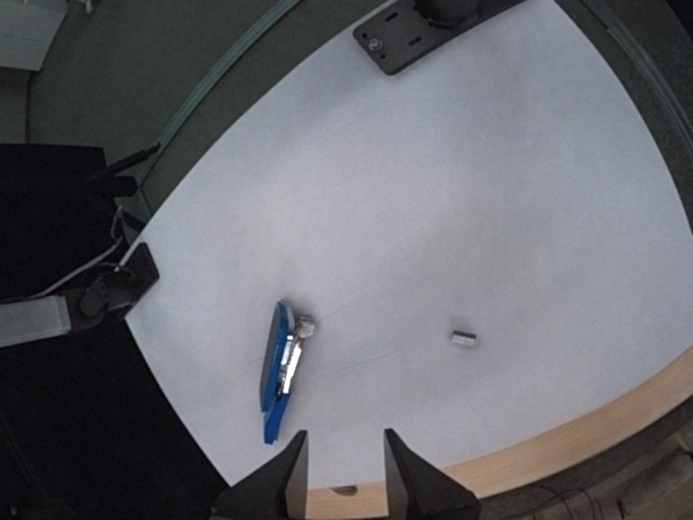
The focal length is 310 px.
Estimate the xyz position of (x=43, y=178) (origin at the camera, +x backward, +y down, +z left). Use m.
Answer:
(-0.863, -0.352, 1.305)

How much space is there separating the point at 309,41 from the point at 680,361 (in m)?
1.293

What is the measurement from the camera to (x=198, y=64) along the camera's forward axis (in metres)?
1.132

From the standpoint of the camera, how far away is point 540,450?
0.941 feet

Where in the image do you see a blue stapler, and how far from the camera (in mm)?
[271,383], 314 mm

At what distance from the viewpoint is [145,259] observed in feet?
1.389

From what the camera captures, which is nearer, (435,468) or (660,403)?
(435,468)

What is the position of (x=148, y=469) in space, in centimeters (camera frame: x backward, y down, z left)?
(-90.9, 87.3, 82.4)

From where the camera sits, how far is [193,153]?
1198 mm

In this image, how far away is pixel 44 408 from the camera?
0.709 metres

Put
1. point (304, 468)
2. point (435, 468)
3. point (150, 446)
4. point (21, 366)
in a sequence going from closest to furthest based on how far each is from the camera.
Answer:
point (435, 468) < point (304, 468) < point (21, 366) < point (150, 446)

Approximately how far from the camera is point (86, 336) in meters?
1.045

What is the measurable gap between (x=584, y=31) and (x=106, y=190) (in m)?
2.059

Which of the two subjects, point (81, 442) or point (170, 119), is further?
point (170, 119)

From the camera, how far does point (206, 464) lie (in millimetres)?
1140

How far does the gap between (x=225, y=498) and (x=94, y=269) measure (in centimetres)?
167.7

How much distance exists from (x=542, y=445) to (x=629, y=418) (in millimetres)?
123

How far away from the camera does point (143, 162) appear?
1.312m
